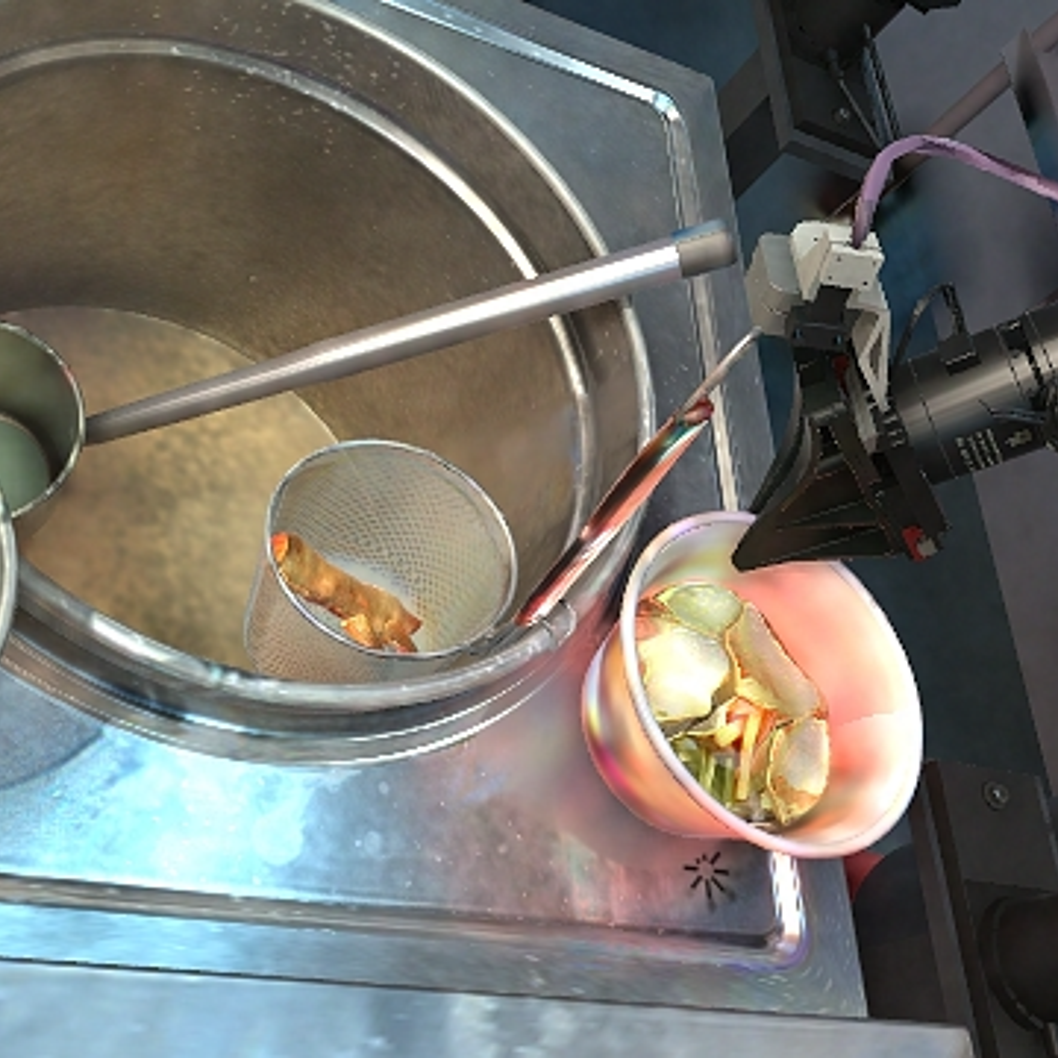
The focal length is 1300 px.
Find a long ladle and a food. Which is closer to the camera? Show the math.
Long ladle: pixel (27, 398), depth ≈ 83.3 cm
Food: pixel (794, 780), depth ≈ 62.0 cm
Comparison: 62.0 < 83.3
Answer: food
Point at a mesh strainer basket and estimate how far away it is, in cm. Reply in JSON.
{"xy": [345, 498], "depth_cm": 73.9}
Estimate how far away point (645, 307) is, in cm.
80.3
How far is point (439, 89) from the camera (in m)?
0.76
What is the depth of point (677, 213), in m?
0.86
